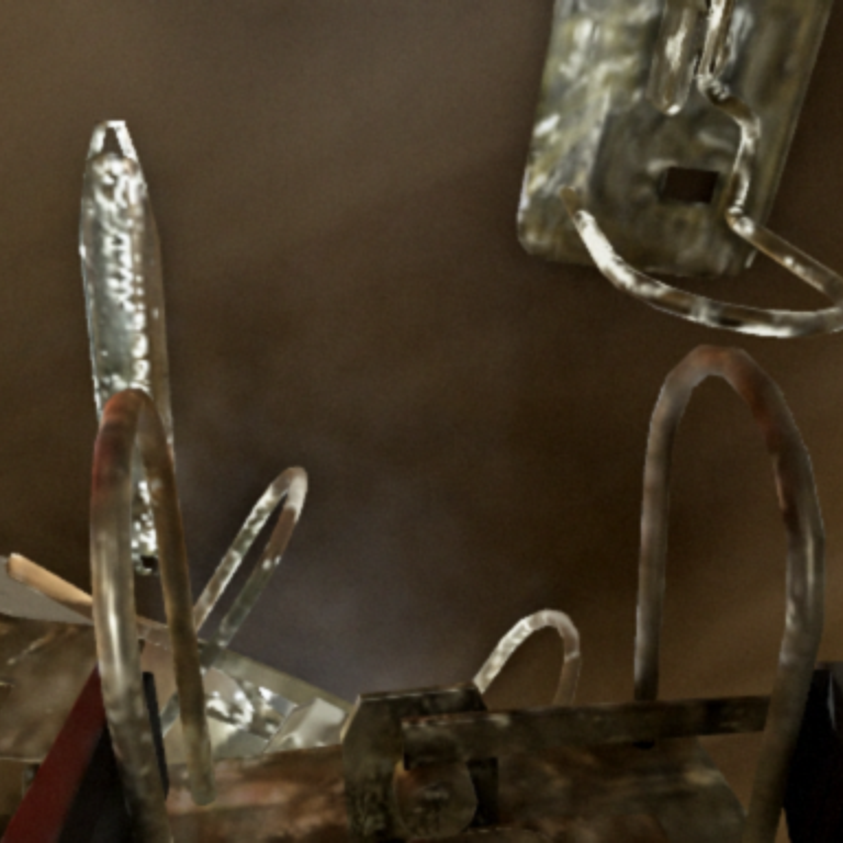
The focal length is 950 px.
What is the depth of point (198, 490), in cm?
24.8
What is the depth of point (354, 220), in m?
0.214
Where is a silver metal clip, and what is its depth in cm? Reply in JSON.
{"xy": [664, 97], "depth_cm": 18.5}
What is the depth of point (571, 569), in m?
0.259
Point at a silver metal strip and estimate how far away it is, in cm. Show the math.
Pixel: (119, 282)
Opposite edges: (86, 294), (162, 287)
Size in the image = sqrt((162 - 86)^2 + (294 - 287)^2) = 76 px
Real size ≈ 1.8 cm
Distance = focal length * real size / size in the image = 950 * 1.8 / 76 = 22.5 cm
